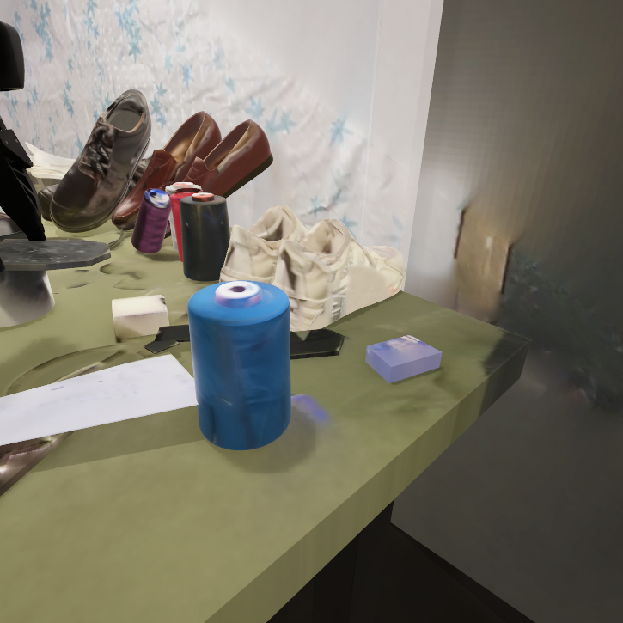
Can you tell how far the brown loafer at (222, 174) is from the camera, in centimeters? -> 68.3 cm.
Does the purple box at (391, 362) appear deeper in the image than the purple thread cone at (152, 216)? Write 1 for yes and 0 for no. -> 0
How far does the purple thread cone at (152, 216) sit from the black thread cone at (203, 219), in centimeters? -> 11.7 cm.
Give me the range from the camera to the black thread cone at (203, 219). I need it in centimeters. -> 52.8 cm.
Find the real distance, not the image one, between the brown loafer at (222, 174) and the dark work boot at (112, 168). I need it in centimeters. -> 21.3 cm.
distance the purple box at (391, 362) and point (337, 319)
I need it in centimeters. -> 11.7 cm.
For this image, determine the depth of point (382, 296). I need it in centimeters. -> 52.0 cm.
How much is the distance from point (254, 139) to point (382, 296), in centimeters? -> 37.4 cm.
